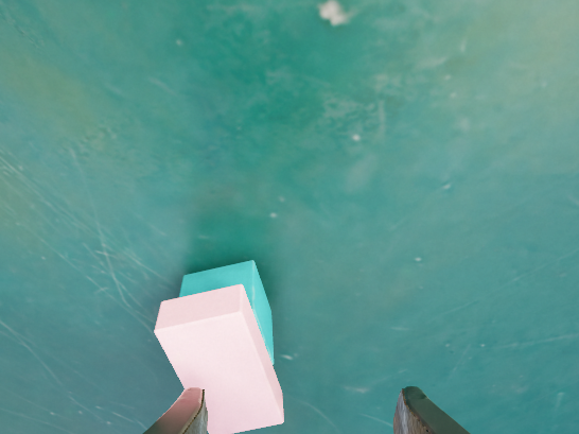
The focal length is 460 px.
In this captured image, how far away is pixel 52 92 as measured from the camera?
0.477 feet

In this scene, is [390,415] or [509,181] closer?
[509,181]

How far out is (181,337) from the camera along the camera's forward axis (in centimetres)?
14.5

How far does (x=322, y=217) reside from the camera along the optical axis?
6.97 inches

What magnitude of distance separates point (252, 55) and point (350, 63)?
0.102 feet

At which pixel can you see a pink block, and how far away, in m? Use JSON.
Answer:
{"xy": [223, 320], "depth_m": 0.142}

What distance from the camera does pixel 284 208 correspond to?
0.570ft

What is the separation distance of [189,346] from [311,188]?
6.9cm

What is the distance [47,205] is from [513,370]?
226 mm

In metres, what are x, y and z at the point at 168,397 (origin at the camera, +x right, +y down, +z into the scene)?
(-0.059, 0.088, 0.226)

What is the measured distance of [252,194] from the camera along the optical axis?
0.557 ft

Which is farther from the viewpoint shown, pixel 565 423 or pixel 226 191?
pixel 565 423

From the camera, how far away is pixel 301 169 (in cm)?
16.6

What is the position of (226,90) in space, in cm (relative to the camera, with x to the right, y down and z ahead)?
(-2.0, -4.1, 14.9)

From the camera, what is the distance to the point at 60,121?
0.150m

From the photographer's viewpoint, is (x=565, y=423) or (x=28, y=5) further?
(x=565, y=423)

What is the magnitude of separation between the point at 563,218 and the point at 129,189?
168 millimetres

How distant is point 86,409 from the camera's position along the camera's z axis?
227mm
